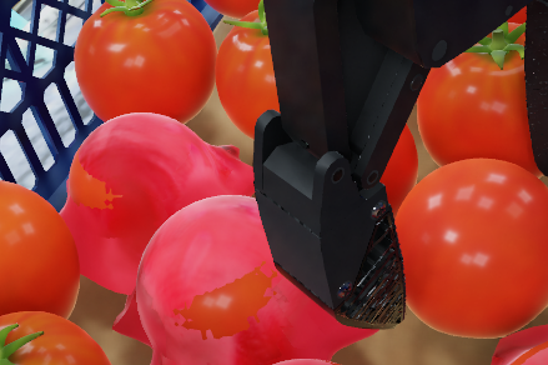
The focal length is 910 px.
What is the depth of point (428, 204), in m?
0.299
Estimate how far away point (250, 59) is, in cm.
37.7
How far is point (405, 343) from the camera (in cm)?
33.4
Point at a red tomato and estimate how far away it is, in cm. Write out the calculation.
Location: (469, 250)
Edge pixels: (471, 158), (496, 337)
Size in pixels = sqrt((496 - 471)^2 + (337 - 158)^2) = 181 px
Actual size: about 6.0 cm
Distance from the camera = focal length * actual size / size in pixels = 910 * 6.0 / 181 = 30.2 cm
